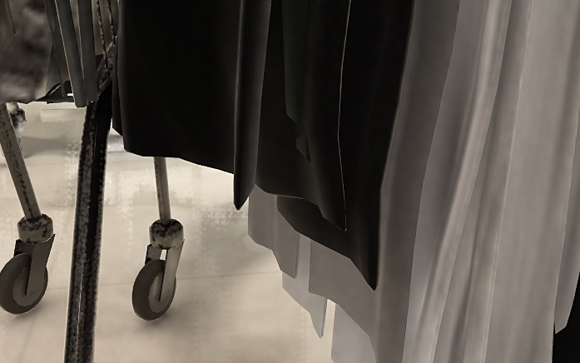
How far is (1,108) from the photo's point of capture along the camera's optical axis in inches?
38.18

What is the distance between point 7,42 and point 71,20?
61mm

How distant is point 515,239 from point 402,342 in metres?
0.11

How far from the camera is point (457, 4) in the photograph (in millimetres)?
392

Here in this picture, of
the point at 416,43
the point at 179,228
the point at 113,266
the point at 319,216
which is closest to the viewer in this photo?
the point at 416,43

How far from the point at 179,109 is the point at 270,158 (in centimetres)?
8.3

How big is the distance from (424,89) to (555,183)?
0.370 ft

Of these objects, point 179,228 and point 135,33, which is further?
point 179,228

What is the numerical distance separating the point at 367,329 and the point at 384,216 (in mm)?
123

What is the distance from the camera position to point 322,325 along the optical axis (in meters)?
0.69

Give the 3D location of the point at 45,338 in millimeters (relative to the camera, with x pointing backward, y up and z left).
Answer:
(-1023, -242, 377)

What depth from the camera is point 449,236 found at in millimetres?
447

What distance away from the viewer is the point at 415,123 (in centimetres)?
42.6

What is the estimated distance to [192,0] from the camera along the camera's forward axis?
415 millimetres

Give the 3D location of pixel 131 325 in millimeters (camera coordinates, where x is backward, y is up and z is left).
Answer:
(-1064, -230, 255)

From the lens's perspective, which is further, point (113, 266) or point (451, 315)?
point (113, 266)

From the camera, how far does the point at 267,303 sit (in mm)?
1136

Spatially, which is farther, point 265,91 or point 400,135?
point 265,91

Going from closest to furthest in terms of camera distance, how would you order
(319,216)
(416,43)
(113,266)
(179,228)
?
(416,43), (319,216), (179,228), (113,266)

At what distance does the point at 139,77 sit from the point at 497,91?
236mm

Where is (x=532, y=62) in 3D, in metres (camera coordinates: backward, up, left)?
(-0.452, 0.081, -0.166)

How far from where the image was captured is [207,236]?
1408 mm

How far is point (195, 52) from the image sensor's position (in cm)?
42.6
